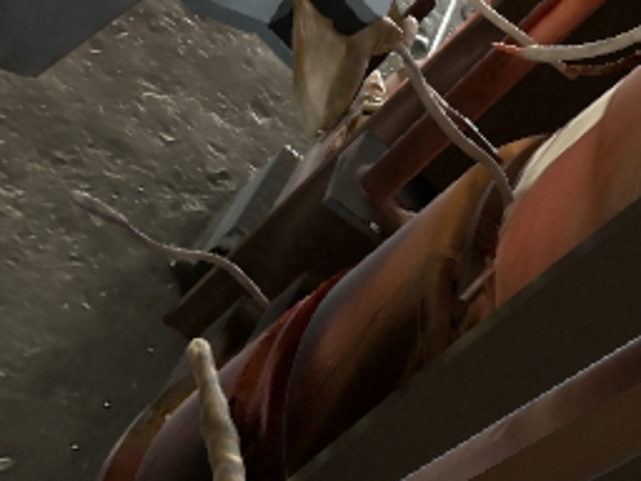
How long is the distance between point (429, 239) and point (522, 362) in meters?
0.157

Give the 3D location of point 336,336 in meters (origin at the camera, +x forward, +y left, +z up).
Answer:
(0.445, -0.006, -0.032)

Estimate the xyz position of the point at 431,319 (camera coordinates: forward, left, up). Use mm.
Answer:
(395, -33, -23)

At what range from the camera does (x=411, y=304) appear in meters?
0.406

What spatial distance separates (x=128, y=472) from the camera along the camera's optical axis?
0.540 meters

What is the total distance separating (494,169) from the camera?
1.335 feet

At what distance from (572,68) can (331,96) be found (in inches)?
4.68

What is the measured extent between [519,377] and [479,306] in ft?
0.410

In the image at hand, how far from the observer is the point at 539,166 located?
404 millimetres

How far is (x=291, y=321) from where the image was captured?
0.489 meters

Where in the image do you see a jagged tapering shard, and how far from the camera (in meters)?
(326,93), 0.378 meters

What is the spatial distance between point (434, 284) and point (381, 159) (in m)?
0.140

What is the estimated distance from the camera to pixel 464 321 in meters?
0.388

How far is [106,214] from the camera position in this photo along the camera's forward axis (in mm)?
481

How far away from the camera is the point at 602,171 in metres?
0.362
